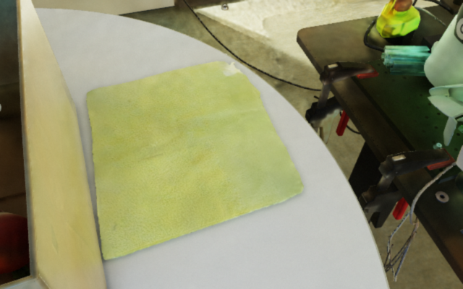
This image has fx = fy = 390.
1. Does the width of the yellow-green towel exceed 10 cm? Format: JSON
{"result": true}
2. Roughly how far is the stop button @ (x=398, y=20) from the yellow-green towel @ (x=211, y=131) in the actual scene in centimetres? Format: JSON
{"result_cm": 45.3}
3. Which is farther from the spot the photo was taken from, the cord @ (x=438, y=176) or the stop button? Format: JSON
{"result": "stop button"}
